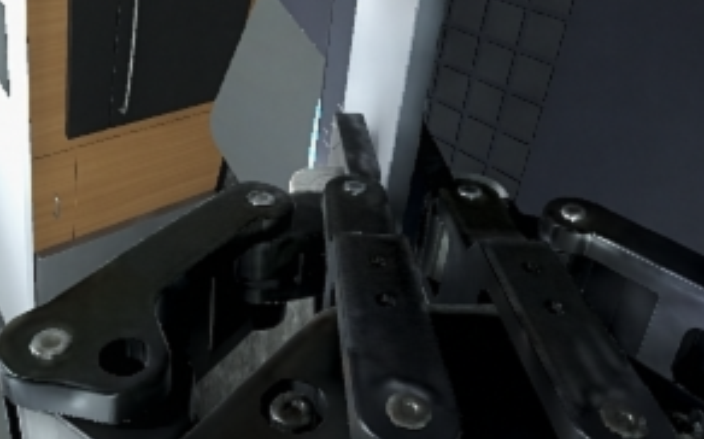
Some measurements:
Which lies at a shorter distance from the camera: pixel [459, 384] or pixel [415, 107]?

pixel [459, 384]

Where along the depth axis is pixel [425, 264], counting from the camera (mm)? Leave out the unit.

140

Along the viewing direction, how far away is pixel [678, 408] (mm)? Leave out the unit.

97

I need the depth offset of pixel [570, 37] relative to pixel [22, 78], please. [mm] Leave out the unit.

-1344

